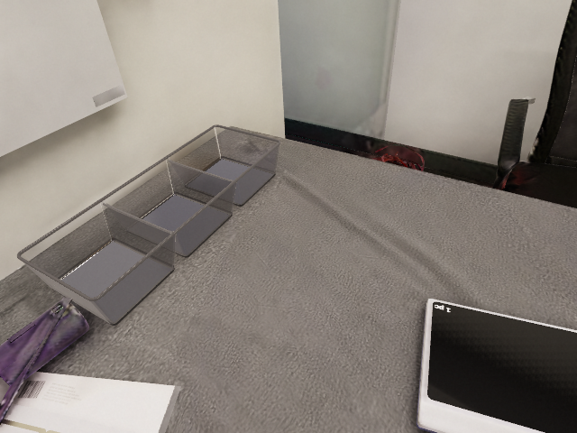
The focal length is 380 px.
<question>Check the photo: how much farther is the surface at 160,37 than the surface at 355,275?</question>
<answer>0.104 m</answer>
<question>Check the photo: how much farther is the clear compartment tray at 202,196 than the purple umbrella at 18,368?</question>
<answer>0.200 m</answer>
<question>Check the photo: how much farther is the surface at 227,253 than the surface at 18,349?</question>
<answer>0.130 m</answer>
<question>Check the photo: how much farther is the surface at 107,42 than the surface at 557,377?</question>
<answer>0.132 m</answer>
